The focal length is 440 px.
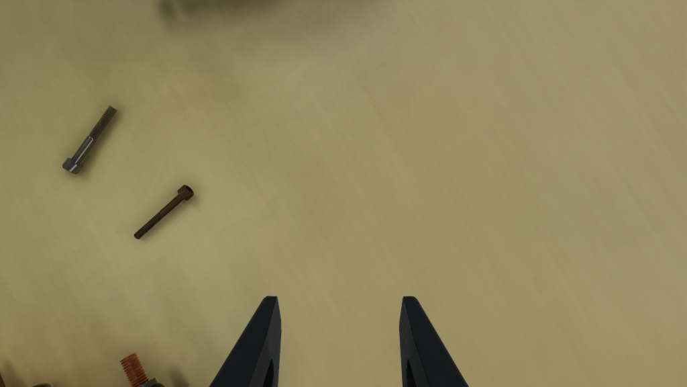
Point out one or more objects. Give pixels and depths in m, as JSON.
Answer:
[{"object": "thin dark brown bolt", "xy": [188, 194], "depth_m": 0.223}]

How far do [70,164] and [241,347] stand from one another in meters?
0.185

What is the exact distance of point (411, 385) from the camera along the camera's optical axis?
106mm

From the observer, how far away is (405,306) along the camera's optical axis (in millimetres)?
109

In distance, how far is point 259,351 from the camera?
0.092m

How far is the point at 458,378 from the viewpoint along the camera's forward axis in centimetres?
8.5

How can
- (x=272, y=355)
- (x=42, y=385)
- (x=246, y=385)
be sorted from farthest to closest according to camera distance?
(x=42, y=385), (x=272, y=355), (x=246, y=385)

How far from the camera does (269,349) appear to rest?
0.102 metres

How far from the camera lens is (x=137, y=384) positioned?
198 mm

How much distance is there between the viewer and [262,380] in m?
0.095

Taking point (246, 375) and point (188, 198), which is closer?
point (246, 375)

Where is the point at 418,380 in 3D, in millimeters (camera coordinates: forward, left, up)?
(93, -16, -39)

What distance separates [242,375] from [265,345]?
0.038 feet

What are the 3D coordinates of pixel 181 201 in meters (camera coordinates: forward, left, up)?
(0.226, 0.083, -0.004)

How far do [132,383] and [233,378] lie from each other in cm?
14.5

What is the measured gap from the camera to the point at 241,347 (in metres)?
0.094

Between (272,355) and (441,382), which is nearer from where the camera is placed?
(441,382)
